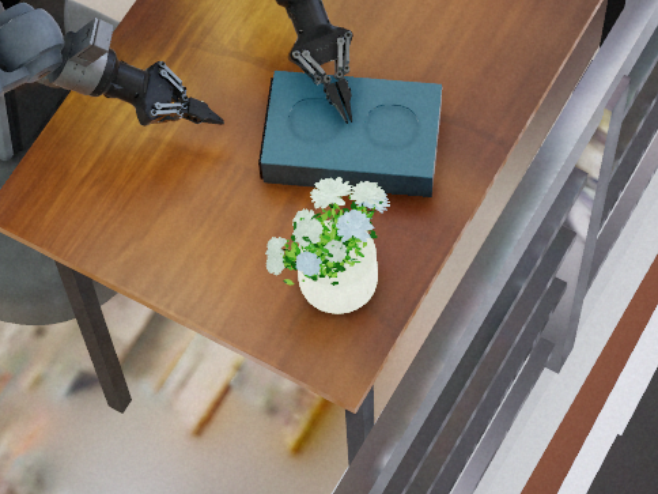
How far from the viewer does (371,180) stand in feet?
8.530

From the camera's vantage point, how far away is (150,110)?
2.567 metres

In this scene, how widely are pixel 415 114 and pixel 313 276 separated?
1.021ft

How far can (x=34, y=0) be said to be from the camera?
2.759 m

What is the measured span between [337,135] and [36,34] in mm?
435

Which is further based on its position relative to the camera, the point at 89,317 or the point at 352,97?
the point at 89,317

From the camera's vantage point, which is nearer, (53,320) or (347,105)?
(347,105)

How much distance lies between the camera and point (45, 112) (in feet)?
10.305

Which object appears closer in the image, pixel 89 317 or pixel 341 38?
pixel 341 38

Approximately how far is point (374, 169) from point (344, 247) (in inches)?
6.54

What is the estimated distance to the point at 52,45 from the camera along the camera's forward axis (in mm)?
2484

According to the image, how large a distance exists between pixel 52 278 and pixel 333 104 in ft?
2.525

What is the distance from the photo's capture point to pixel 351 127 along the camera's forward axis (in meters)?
2.611

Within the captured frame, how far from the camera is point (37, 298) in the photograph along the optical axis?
10.458 ft

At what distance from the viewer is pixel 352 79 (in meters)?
2.644

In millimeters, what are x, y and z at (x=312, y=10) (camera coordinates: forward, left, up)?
(2576, 23, 322)

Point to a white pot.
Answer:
(336, 275)

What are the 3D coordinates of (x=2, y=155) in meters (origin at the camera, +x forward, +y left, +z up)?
(3.112, 0.538, 0.150)
